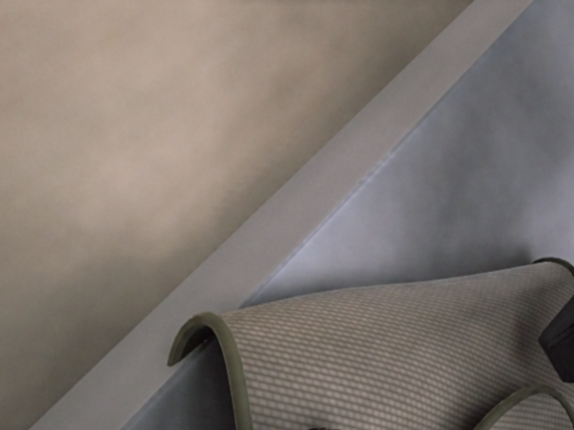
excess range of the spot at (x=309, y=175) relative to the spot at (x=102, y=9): 0.029 m
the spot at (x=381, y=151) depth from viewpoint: 0.132 m
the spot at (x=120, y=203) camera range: 0.116 m
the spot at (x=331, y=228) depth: 0.123 m
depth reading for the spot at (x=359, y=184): 0.126 m
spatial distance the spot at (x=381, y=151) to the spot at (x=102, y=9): 0.057 m
